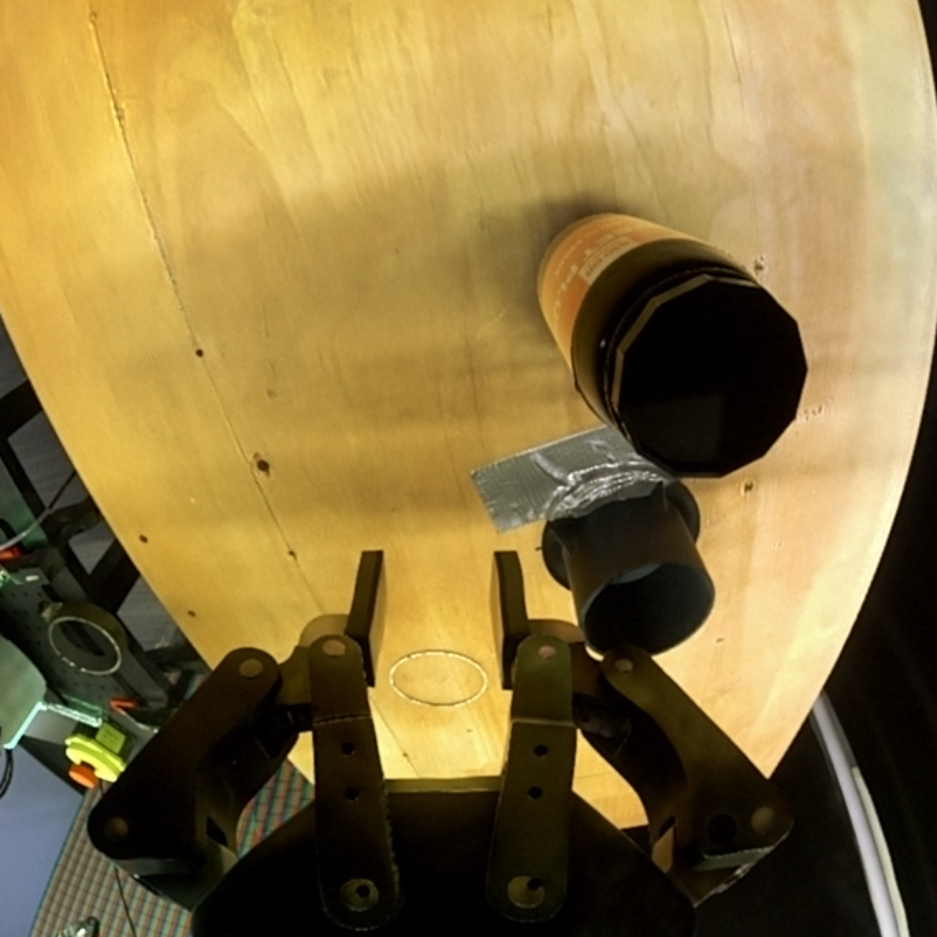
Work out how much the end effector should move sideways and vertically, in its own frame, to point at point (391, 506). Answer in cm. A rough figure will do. left by 2 cm and down by 7 cm
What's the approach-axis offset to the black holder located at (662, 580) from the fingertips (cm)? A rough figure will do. approx. 12 cm
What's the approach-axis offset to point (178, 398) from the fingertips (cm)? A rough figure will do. approx. 15 cm
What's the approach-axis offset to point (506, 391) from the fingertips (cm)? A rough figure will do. approx. 13 cm
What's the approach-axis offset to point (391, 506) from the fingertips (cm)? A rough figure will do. approx. 14 cm
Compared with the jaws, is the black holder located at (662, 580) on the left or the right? right
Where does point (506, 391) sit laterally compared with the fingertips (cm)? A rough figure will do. right by 4 cm
